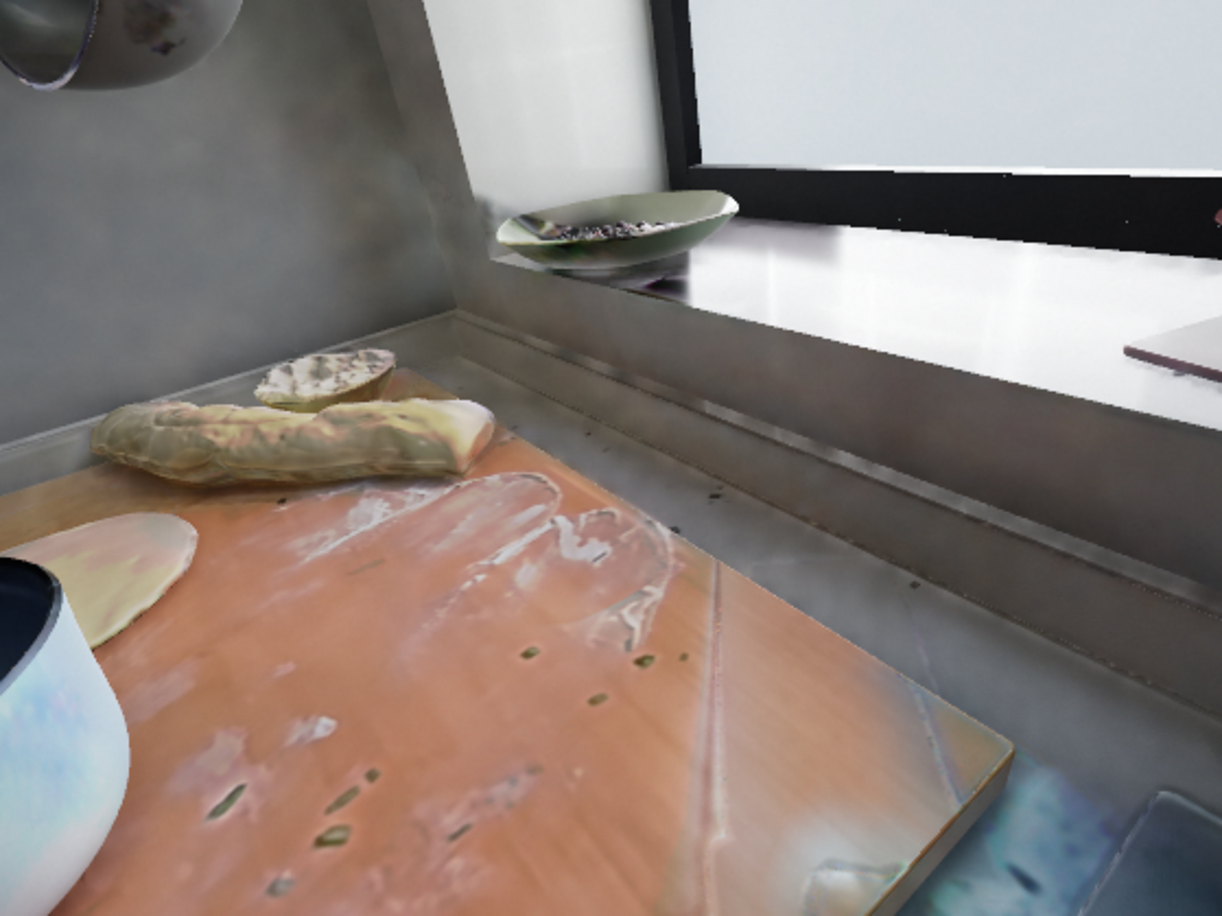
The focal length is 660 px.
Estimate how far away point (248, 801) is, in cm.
25.8
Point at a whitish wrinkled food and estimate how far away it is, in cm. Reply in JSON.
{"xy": [355, 368], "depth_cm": 56.8}
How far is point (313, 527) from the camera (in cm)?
42.6
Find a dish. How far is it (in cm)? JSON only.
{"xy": [691, 206], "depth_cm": 63.1}
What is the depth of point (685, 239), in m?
0.524
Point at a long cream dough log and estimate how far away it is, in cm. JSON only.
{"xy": [420, 433], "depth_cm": 45.6}
